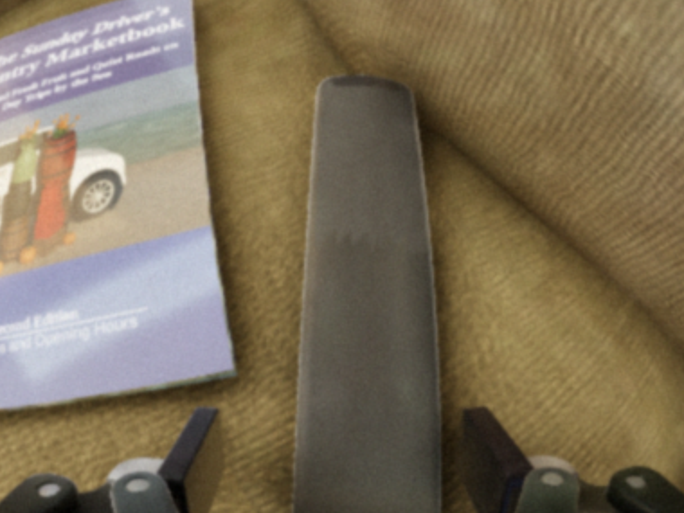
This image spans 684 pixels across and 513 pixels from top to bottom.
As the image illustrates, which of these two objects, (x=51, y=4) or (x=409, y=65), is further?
(x=51, y=4)

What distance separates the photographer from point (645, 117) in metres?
0.109

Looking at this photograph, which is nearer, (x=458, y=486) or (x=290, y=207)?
(x=458, y=486)

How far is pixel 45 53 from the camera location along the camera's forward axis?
0.640 feet

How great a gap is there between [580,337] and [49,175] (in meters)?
0.229

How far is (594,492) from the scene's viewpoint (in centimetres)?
7.7

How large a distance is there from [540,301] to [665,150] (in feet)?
0.253

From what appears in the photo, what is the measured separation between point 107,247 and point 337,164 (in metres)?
0.092

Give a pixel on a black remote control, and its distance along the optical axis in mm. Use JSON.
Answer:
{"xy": [386, 474], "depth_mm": 118}

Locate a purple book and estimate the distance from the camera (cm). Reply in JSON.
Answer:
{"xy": [11, 272], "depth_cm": 14.3}

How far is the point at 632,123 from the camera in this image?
0.115 m

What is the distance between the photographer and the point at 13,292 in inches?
5.49

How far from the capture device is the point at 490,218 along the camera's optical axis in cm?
18.8

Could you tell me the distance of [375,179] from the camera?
0.162 metres

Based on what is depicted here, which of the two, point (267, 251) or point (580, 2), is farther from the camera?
point (267, 251)

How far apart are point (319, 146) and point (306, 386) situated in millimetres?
91

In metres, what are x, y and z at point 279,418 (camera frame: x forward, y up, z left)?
(0.141, -0.054, 0.020)

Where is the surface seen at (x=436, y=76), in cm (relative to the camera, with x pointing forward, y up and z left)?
(17.8, 7.7, -4.1)

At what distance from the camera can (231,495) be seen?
126 millimetres
